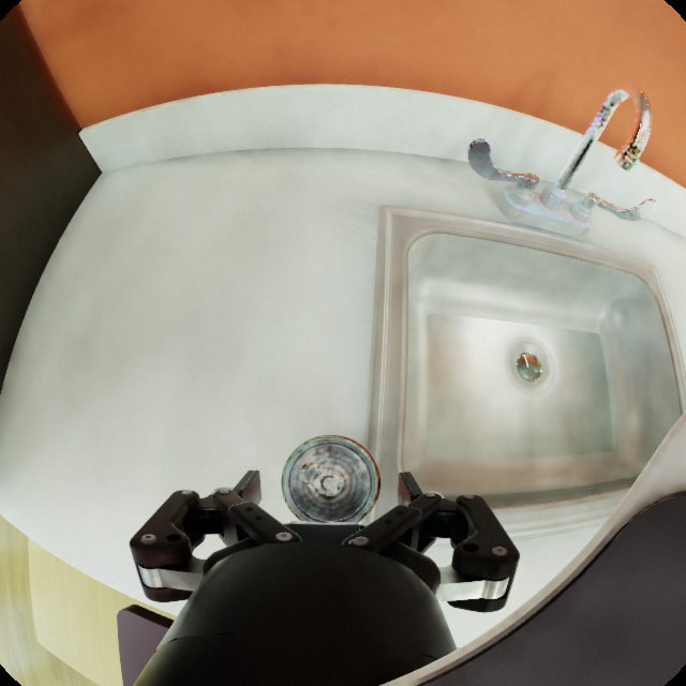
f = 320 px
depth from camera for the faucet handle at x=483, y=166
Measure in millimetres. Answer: Around 306 millimetres.
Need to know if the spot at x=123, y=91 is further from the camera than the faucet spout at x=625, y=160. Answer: Yes.
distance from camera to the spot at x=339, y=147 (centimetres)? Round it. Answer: Around 42 centimetres.
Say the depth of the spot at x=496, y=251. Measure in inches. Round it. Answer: Around 15 inches.
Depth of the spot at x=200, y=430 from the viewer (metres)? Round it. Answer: Around 0.27 metres.
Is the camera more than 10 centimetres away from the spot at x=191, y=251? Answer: Yes.
